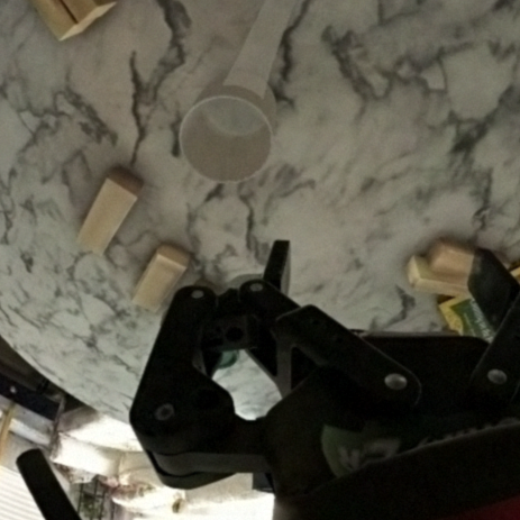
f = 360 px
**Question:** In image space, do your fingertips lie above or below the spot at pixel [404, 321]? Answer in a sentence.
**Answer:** In the picture, the fingertips are above the spot at pixel [404, 321].

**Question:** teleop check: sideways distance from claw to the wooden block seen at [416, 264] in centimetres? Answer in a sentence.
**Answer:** The horizontal offset in the image from the tool tip to the wooden block seen at [416, 264] is 4.7 cm to the right.

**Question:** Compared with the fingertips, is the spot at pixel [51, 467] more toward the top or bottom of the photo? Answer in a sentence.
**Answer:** The spot at pixel [51, 467] is closer to the bottom edge than the fingertips.

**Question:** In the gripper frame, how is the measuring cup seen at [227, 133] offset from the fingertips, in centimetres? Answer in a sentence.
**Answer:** Shift 8.5 cm to the left, 4.8 cm up and 5.9 cm forward.

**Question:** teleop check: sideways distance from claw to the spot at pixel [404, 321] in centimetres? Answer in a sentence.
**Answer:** The horizontal offset in the image from the tool tip to the spot at pixel [404, 321] is 5.7 cm to the right.

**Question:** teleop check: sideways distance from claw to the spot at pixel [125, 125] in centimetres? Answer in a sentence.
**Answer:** The horizontal offset in the image from the tool tip to the spot at pixel [125, 125] is 15.1 cm to the left.

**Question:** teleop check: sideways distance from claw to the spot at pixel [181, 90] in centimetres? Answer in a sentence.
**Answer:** The horizontal offset in the image from the tool tip to the spot at pixel [181, 90] is 11.0 cm to the left.

